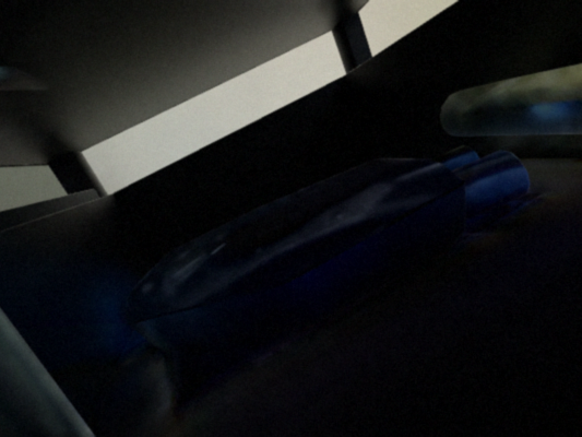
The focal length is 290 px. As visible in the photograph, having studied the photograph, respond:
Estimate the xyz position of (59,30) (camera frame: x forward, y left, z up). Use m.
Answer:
(0.110, 0.089, 0.072)

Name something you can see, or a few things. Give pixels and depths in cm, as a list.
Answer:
- tube (519, 109): 12.7 cm

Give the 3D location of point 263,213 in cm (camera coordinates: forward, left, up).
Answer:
(14.9, 1.4, 0.3)

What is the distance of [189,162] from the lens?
29.3 cm

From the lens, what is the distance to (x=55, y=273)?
159 mm

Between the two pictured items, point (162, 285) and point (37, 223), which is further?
point (37, 223)

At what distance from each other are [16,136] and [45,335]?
0.135m

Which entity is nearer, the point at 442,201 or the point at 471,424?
the point at 471,424

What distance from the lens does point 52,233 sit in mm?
172

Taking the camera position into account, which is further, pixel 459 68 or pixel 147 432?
pixel 459 68

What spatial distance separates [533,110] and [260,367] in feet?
0.497

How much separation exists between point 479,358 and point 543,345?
15 millimetres

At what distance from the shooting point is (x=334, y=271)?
0.353 feet

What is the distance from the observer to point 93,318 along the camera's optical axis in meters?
0.171

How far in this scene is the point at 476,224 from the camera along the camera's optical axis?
0.442 ft

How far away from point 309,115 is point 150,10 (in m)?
0.203

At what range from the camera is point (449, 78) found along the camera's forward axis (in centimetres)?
19.3

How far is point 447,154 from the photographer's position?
153mm
